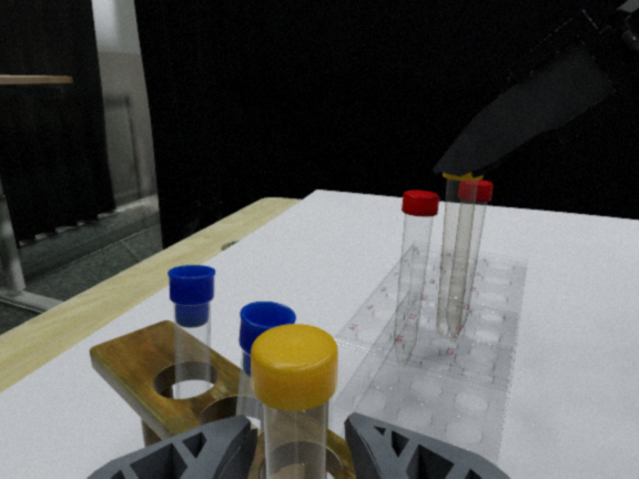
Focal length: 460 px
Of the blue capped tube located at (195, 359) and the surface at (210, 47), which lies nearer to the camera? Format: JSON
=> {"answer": "blue capped tube located at (195, 359)"}
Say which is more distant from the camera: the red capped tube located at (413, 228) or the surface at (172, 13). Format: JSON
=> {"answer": "surface at (172, 13)"}
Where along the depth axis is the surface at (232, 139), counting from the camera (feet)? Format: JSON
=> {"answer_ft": 5.7}
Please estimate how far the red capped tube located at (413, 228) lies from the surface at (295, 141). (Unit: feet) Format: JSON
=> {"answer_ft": 4.7}
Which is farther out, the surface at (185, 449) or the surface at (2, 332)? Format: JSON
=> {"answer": "surface at (2, 332)"}
